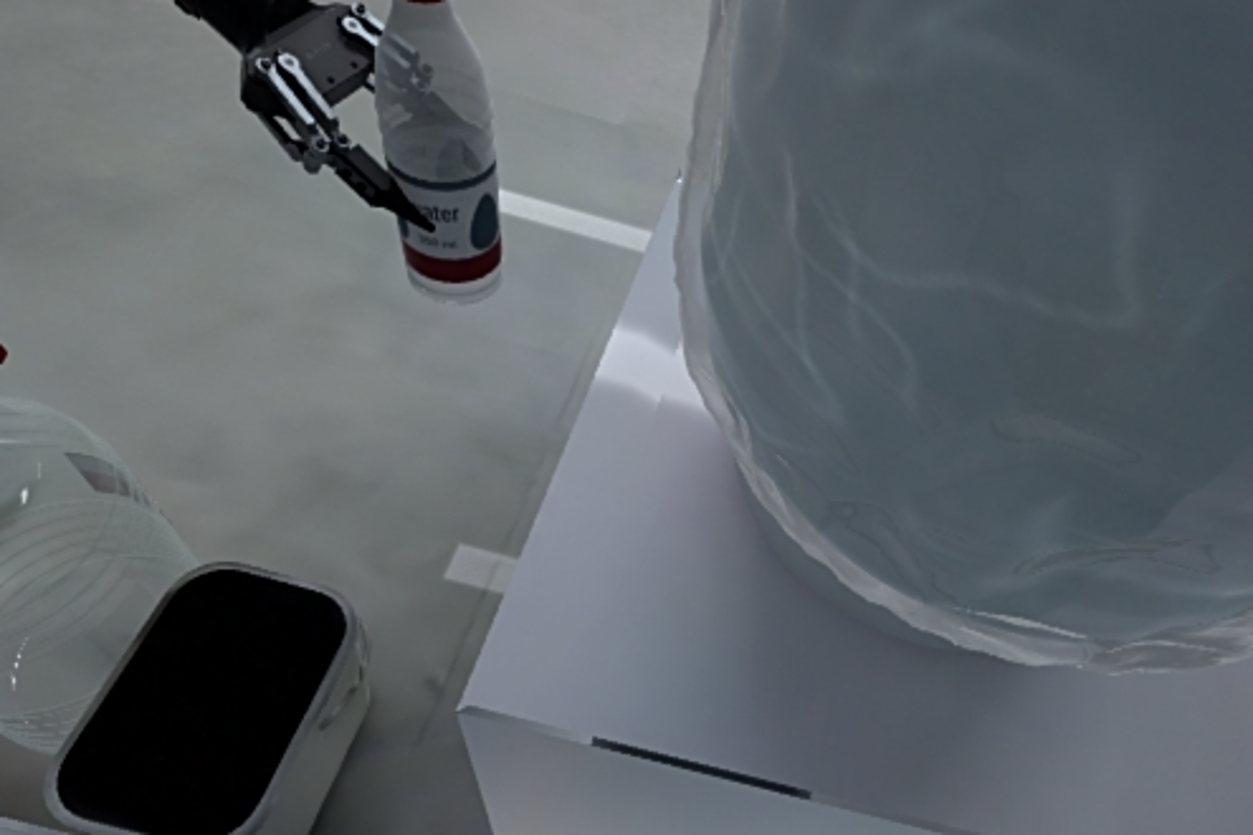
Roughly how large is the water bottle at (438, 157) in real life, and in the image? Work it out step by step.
Real span ≈ 18.4 cm
Edge pixels: (425, 5), (452, 303)
Span in the image = √((452 − 425)² + (303 − 5)²) = 299 px
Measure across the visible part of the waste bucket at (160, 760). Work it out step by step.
Real span ≈ 25.9 cm
Edge pixels: (116, 667), (336, 772)
Span in the image = √((336 − 116)² + (772 − 667)²) = 244 px
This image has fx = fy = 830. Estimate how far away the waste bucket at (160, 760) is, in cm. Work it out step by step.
Depth = focal length × real span ÷ span in the image = 830 × 25.9 ÷ 244 = 88.1 cm
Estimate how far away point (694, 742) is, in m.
0.272
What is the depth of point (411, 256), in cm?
53.1
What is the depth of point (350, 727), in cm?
99.7
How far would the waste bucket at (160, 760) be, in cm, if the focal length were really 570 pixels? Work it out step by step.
Depth = focal length × real span ÷ span in the image = 570 × 25.9 ÷ 244 = 60.5 cm
